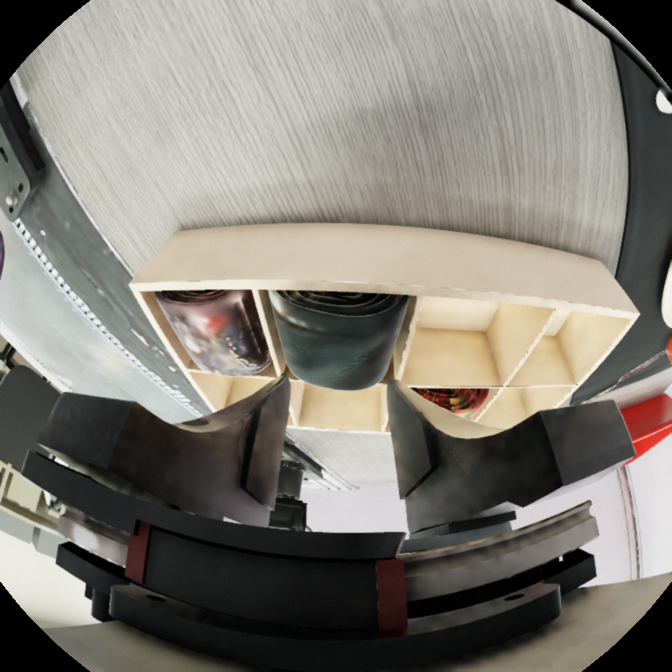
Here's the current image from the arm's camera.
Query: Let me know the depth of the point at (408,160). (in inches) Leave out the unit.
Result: 4.9
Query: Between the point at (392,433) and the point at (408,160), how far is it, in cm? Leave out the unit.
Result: 13.7
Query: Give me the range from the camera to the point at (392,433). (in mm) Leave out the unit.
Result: 129
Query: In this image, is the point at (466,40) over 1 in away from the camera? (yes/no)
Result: yes
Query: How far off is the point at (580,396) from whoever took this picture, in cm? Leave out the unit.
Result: 27.9
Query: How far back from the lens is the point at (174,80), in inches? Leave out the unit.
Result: 3.5
